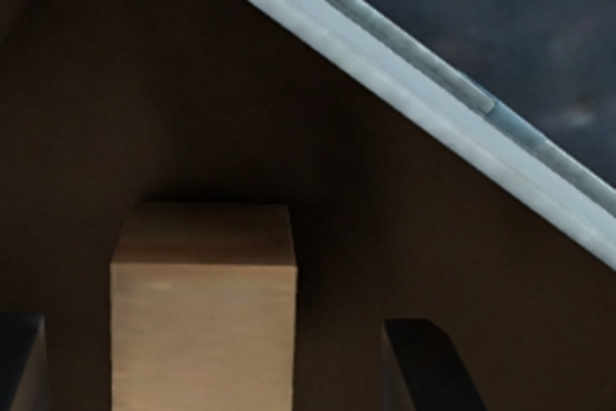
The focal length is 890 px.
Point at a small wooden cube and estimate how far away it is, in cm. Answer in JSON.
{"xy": [170, 367], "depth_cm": 14.3}
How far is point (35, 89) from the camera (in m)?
0.164
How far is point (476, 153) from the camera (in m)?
0.093
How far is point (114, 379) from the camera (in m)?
0.143
